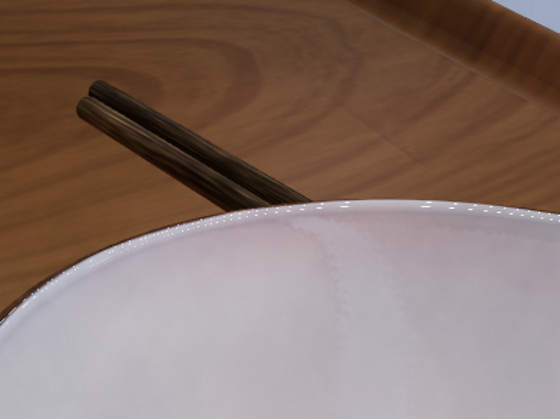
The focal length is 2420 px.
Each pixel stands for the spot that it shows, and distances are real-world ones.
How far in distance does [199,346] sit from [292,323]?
0.012 m

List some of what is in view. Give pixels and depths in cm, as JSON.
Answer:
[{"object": "brown wooden chopstick", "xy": [161, 152], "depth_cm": 36.5}]

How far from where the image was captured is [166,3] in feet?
1.654

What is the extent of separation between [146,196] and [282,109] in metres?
0.051

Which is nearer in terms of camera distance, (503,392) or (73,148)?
(503,392)

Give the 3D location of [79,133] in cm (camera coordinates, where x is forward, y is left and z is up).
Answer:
(44.1, 3.7, 1.4)

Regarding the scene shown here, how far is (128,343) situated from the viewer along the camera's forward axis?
0.834 feet

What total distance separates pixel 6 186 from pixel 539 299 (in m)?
0.163

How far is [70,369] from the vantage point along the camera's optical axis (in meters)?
0.246

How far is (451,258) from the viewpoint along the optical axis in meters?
0.273

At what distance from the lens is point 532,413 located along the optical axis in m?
0.278

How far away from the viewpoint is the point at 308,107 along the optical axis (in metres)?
0.465

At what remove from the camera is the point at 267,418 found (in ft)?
0.886

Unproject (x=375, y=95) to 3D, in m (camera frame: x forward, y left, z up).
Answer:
(0.476, -0.019, 0.023)

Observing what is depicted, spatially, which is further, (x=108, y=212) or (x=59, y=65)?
(x=59, y=65)

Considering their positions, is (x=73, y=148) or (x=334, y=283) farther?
(x=73, y=148)

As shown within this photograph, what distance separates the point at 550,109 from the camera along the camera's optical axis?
1.577ft

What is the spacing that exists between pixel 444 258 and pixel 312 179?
16.5cm
